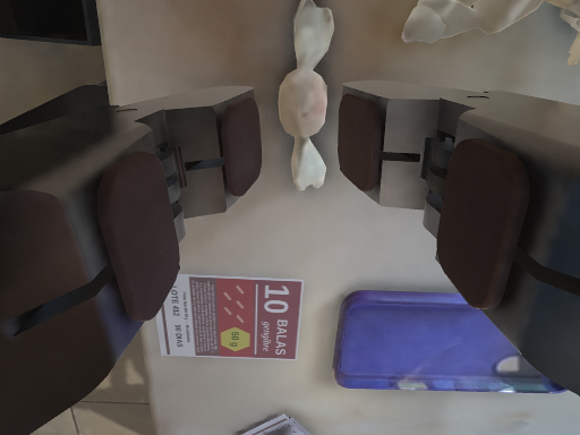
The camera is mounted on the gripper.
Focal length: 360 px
### Quick one: depth of the spot at (126, 137)?
1: 4.9 inches
2: 2.6 inches
3: 9.1 inches
2

### Determine whether the red label card at (264, 303) is positioned at a distance of less than 6.6 inches from the camera.
1: Yes
2: No
2

### Who is nearer to the camera, the spot at (1, 52) or the spot at (263, 434)?
1: the spot at (1, 52)
2: the spot at (263, 434)
2

### What's nearer the camera in this picture, the spot at (402, 386) or the spot at (468, 165)?
1: the spot at (402, 386)
2: the spot at (468, 165)
2

### distance camera the spot at (116, 290)
1: 5.0 inches
2: 2.4 inches
2

### Tell me the distance between the camera and the spot at (233, 357).
1: 9.7 inches
2: 4.5 inches
1

